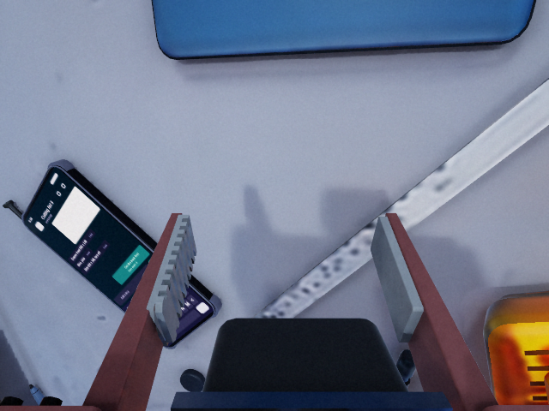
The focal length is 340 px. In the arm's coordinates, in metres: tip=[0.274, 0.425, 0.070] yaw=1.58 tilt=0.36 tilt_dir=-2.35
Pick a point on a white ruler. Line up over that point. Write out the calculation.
White ruler: at (461, 169)
Spot straight below the gripper: (314, 171)
Offset right in the picture ≈ 0.077 m
Offset up in the picture ≈ 0.009 m
Picture right, in the arm's axes = (cos(yaw), sin(yaw)) = (cos(1.58), sin(1.58)) = (-0.009, 1.000)
Picture up, in the arm's axes = (-sin(yaw), cos(yaw)) = (-1.000, -0.009)
Move = offset right · picture right + offset up · picture up = 0.077 · (-0.009, 1.000) + 0.009 · (-1.000, -0.009) = (-0.010, 0.077) m
New position = tip + move = (0.274, 0.425) + (-0.010, 0.077) = (0.264, 0.502) m
Distance to move = √((-0.010)² + 0.077²) = 0.078 m
Already lined up (within 0.02 m)? 0.078 ≥ 0.02, so no
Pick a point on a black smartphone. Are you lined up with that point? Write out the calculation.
Black smartphone: at (66, 207)
Spot straight below the gripper: (314, 171)
Offset right in the picture ≈ -0.179 m
Offset up in the picture ≈ -0.040 m
Picture right, in the arm's axes = (cos(yaw), sin(yaw)) = (cos(1.58), sin(1.58)) = (-0.009, 1.000)
Picture up, in the arm's axes = (-sin(yaw), cos(yaw)) = (-1.000, -0.009)
Move = offset right · picture right + offset up · picture up = -0.179 · (-0.009, 1.000) + (-0.040) · (-1.000, -0.009) = (0.042, -0.179) m
New position = tip + move = (0.274, 0.425) + (0.042, -0.179) = (0.316, 0.246) m
Distance to move = √(0.042² + (-0.179)²) = 0.184 m
Lined up (within 0.02 m)? 0.184 ≥ 0.02, so no
